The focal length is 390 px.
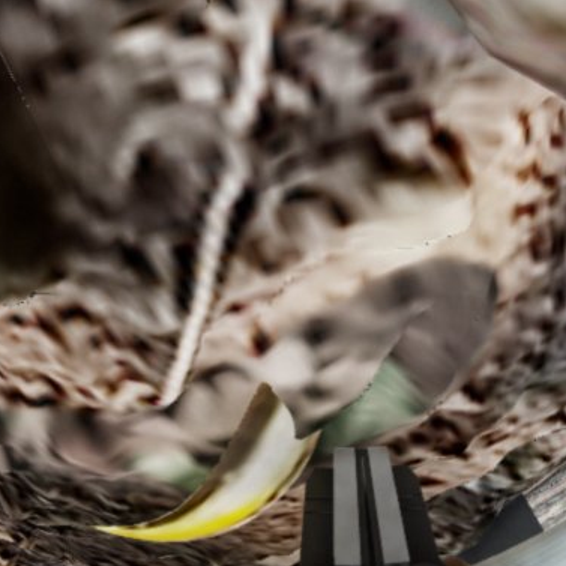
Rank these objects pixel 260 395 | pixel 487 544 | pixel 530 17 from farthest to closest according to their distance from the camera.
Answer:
pixel 487 544
pixel 260 395
pixel 530 17

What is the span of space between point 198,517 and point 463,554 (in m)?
0.174

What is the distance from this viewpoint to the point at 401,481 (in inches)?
3.40

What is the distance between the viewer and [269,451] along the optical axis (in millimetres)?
91

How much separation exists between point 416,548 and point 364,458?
2.8 centimetres

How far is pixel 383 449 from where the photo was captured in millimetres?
93

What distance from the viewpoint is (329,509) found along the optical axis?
8.1cm

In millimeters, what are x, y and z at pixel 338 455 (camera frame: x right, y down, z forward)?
(13, 44, 92)

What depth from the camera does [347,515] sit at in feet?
0.246

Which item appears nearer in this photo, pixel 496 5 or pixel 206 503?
pixel 496 5

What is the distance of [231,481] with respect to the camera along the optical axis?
9.0cm

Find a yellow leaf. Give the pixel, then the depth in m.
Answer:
(231, 493), 0.093 m

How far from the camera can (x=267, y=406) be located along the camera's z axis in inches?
3.38

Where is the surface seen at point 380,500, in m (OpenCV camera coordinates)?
(0.020, 0.050, 0.078)

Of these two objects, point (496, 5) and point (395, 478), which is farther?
point (395, 478)

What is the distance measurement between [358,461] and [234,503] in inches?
1.41

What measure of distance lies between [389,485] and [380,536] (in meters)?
0.015

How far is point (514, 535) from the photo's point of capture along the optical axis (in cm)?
17.0
